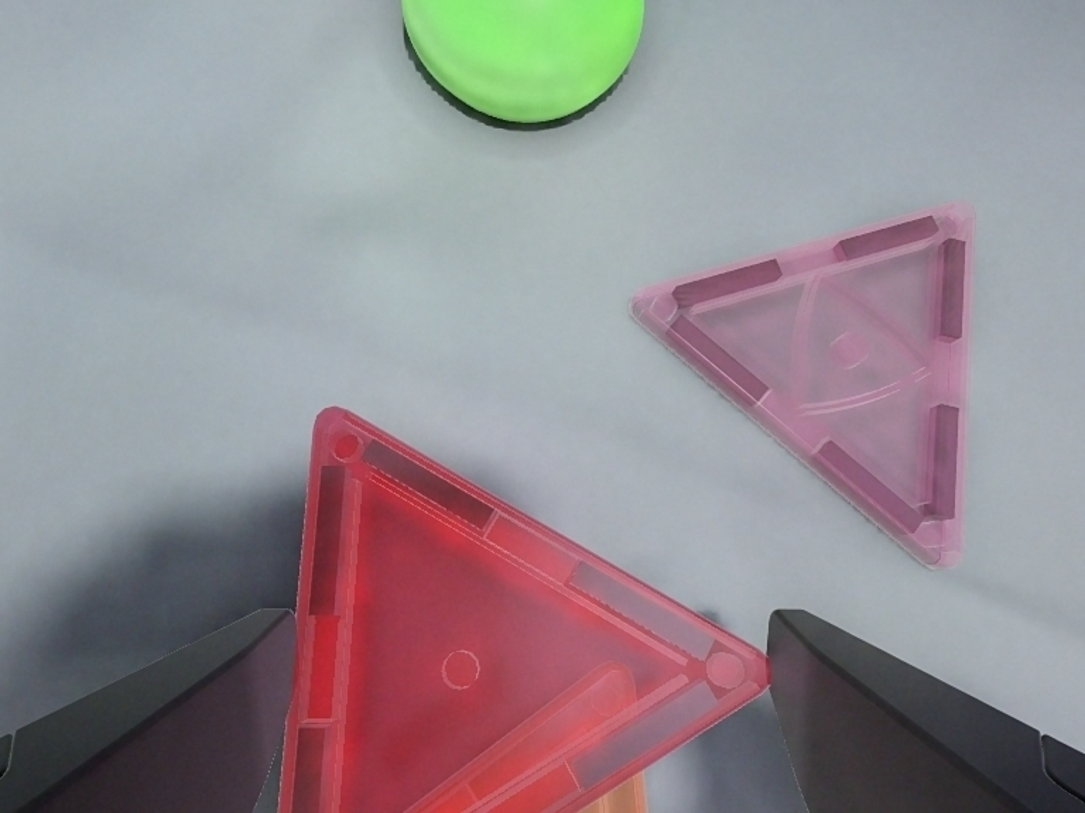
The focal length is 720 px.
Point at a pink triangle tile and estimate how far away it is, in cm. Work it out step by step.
Location: (890, 357)
Edges: (797, 243), (874, 523)
Size in the image = √((874 - 797)² + (523 - 243)²) = 290 px
Actual size ≈ 5.3 cm
Distance = focal length × actual size / size in the image = 720 × 5.3 / 290 = 13.2 cm
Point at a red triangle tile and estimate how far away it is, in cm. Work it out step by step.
Location: (458, 700)
Edges: (296, 608), (759, 650)
Size in the image = √((759 - 296)² + (650 - 608)²) = 465 px
Actual size ≈ 6.2 cm
Distance = focal length × actual size / size in the image = 720 × 6.2 / 465 = 9.6 cm
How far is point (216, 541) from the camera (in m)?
0.12
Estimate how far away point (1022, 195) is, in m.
0.15
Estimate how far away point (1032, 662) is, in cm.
12.4
